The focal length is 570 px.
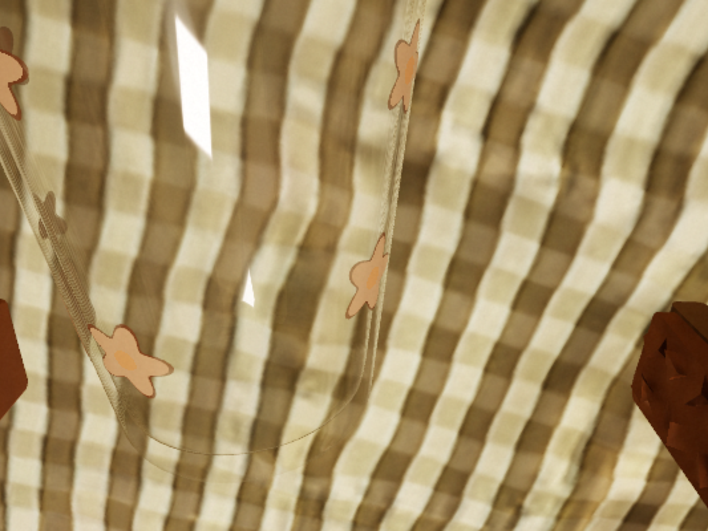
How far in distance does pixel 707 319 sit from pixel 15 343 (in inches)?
3.05

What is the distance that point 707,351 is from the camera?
5.7cm

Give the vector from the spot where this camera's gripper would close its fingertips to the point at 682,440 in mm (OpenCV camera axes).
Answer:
(36, 8, -9)

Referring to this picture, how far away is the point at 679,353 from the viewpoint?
5.9 cm

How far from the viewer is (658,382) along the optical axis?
64mm

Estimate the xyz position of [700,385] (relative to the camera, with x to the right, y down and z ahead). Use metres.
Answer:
(0.034, 0.012, 0.055)

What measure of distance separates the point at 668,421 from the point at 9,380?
73mm

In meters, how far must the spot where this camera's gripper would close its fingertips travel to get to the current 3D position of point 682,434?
0.038

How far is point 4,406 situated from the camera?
0.064 meters

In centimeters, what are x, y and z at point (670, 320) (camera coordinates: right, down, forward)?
(3.5, 0.6, 6.3)

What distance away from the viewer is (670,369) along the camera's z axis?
2.35 inches

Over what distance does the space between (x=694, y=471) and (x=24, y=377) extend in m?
0.074

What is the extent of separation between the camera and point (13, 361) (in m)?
0.066

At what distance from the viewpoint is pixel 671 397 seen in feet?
0.199

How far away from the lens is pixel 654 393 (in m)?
0.064

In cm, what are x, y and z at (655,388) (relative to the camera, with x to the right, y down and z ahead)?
(3.4, 1.4, 6.4)

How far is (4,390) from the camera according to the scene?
64 millimetres
